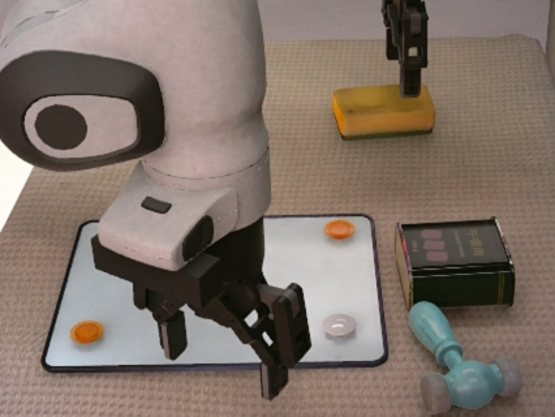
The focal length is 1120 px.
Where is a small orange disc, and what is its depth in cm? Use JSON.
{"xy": [90, 331], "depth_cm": 98.8}
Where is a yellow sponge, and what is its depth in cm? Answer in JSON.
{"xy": [365, 117], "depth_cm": 124.2}
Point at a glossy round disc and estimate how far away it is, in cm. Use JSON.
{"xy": [336, 329], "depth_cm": 96.8}
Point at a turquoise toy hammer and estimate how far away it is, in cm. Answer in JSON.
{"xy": [473, 386], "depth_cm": 87.6}
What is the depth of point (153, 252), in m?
0.713
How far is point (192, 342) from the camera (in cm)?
98.1
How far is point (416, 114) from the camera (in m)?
1.240
